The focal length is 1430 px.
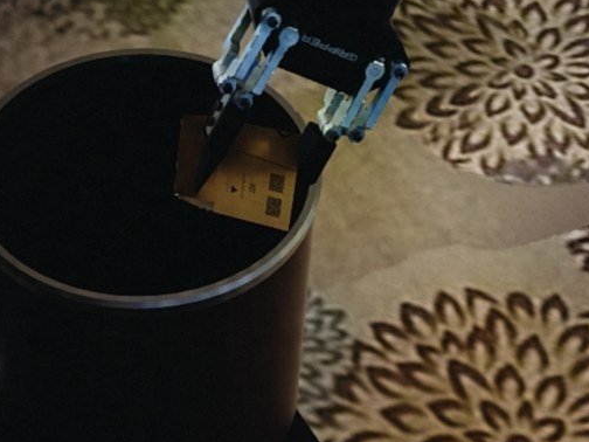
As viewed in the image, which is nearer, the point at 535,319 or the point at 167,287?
the point at 167,287

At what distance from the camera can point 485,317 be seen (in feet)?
7.176

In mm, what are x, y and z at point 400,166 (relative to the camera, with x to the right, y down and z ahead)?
(177, -91, 2396)

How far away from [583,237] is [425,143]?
0.318m

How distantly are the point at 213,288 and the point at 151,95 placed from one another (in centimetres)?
20.8

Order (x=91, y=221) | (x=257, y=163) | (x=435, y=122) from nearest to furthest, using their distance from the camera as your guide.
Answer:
1. (x=257, y=163)
2. (x=91, y=221)
3. (x=435, y=122)

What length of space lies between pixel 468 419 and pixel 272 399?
1132 millimetres

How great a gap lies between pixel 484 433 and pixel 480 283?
0.280 metres

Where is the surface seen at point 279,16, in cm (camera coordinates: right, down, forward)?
(-0.7, -10.3, 72.2)

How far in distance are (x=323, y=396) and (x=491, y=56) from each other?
0.827m

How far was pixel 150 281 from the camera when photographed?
112.5 cm

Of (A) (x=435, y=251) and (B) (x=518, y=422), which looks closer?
(B) (x=518, y=422)

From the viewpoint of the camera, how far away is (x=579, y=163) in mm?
2425

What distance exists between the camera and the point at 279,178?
2.553ft

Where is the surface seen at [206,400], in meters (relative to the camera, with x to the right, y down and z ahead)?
(-0.056, 0.114, 0.911)

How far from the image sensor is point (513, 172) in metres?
2.401

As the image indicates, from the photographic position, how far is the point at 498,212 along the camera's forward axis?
233.7 centimetres

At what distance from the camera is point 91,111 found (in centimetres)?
99.1

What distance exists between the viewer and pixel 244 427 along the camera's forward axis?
37.84 inches

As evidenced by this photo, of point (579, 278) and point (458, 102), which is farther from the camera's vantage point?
point (458, 102)

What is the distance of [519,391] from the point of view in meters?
2.097

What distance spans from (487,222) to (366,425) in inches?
17.84

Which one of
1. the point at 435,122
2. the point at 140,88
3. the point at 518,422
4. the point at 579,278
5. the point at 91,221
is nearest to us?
the point at 140,88
